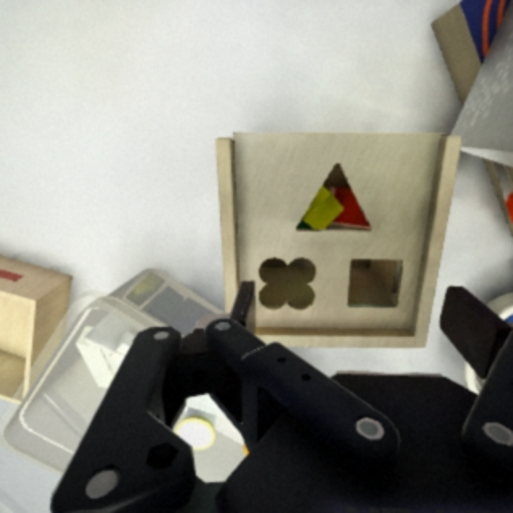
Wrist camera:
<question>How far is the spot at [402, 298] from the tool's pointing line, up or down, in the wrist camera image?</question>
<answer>down: 3.5 centimetres</answer>
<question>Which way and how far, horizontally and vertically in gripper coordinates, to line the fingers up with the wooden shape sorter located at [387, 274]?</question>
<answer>right: 6.1 centimetres, down: 4.3 centimetres</answer>
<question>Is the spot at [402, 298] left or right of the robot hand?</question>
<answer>right</answer>
